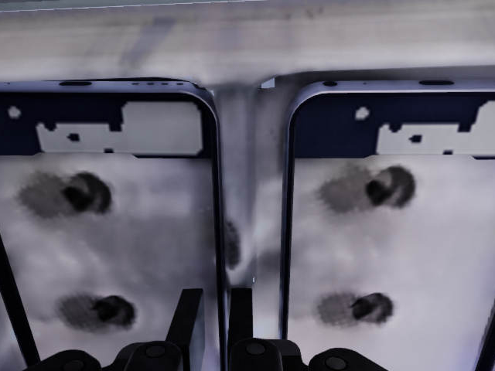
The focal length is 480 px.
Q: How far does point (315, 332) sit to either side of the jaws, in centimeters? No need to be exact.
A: Best guess: 3 cm right.
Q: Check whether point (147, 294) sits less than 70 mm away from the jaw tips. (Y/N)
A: Y
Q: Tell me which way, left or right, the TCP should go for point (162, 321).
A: Left, no doubt.
